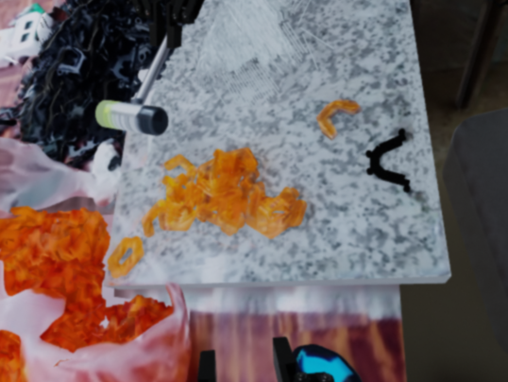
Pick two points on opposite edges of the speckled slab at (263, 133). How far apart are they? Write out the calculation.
Real span ≈ 30.9 cm
Edge pixels: (125, 136), (428, 130)
Apparent span = √((428 − 125)² + (136 − 130)²) = 303 px
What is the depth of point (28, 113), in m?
0.512
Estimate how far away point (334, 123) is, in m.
0.349
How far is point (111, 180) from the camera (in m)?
0.424
